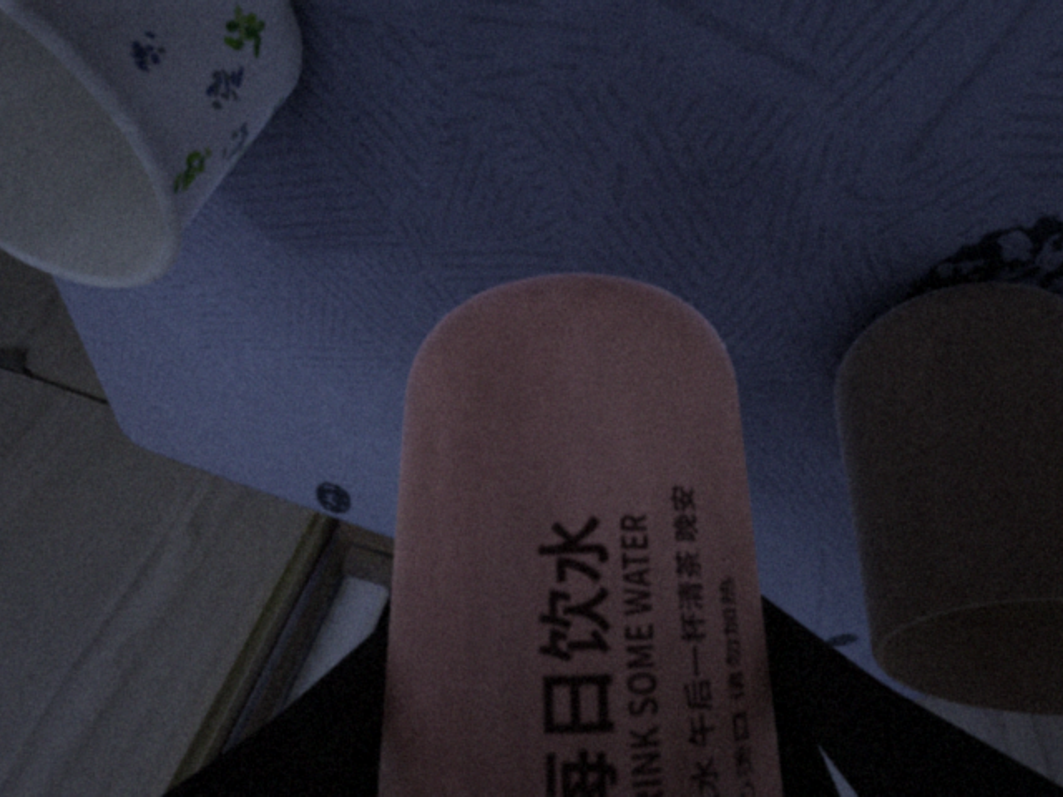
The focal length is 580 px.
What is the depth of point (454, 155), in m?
0.188
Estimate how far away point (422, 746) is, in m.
0.072
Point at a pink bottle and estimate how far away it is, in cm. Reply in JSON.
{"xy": [524, 591], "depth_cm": 7.1}
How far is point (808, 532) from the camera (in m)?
0.308
